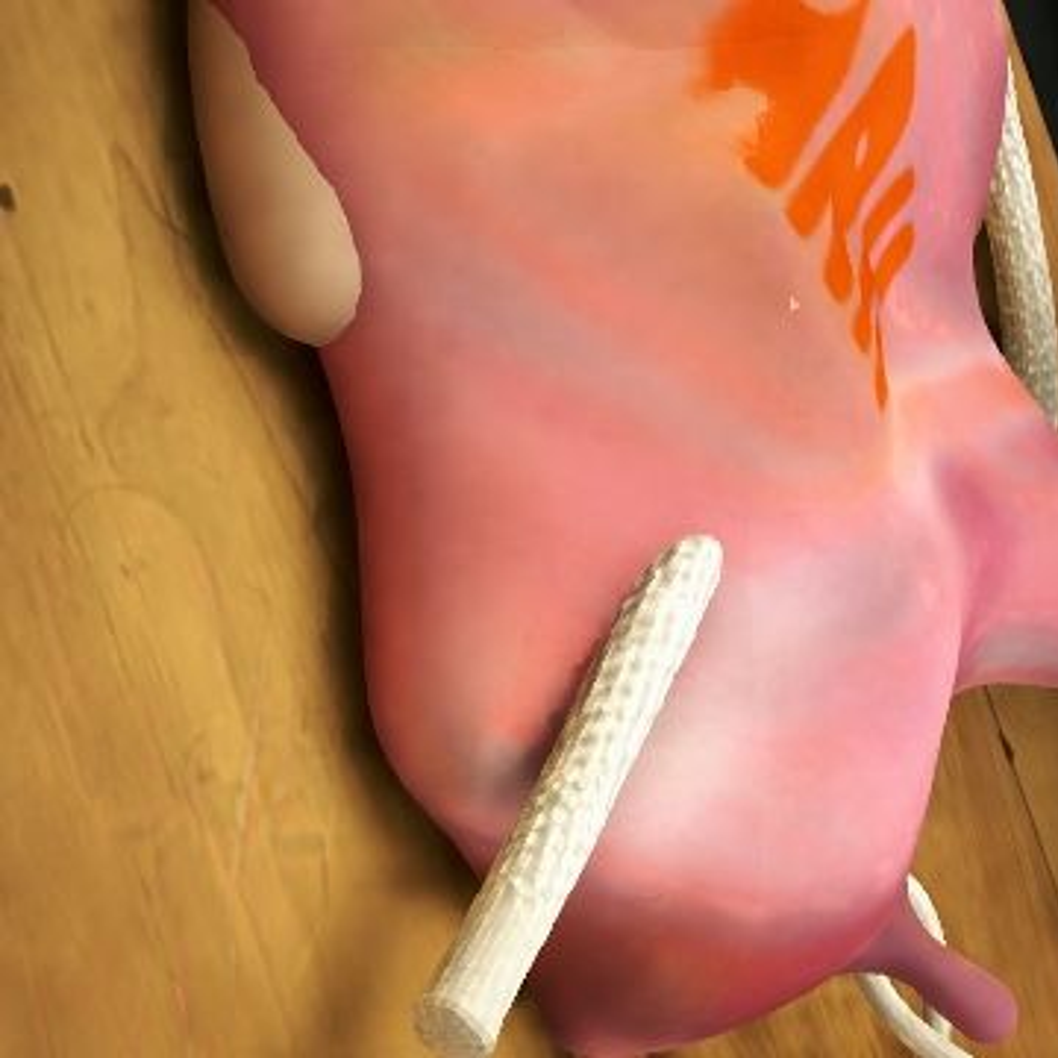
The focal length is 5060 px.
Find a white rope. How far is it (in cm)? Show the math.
Pixel: (627, 665)
Edges: (540, 779), (607, 812)
Apparent size = sqrt((607 - 540)^2 + (812 - 779)^2) = 75 px
Actual size ≈ 1.3 cm
Depth = focal length * actual size / apparent size = 5060 * 1.3 / 75 = 87.7 cm
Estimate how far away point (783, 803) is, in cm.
89.1
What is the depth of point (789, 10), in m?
0.924
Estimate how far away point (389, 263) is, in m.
0.870
